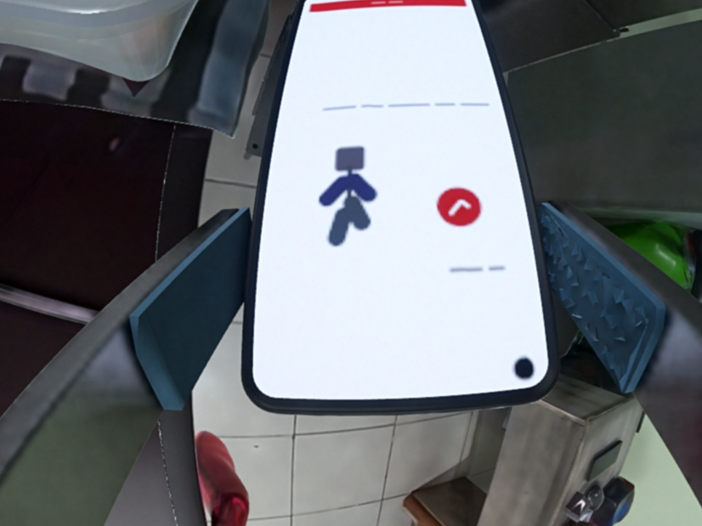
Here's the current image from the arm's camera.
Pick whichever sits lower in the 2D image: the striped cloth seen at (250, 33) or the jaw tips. the jaw tips
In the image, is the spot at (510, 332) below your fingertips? yes
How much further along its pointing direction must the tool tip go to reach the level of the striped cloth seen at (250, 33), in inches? roughly 4.9 inches
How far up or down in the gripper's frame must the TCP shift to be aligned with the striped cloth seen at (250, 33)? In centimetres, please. 7.7 centimetres up
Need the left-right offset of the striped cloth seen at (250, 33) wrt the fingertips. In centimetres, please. 8.2 centimetres to the left
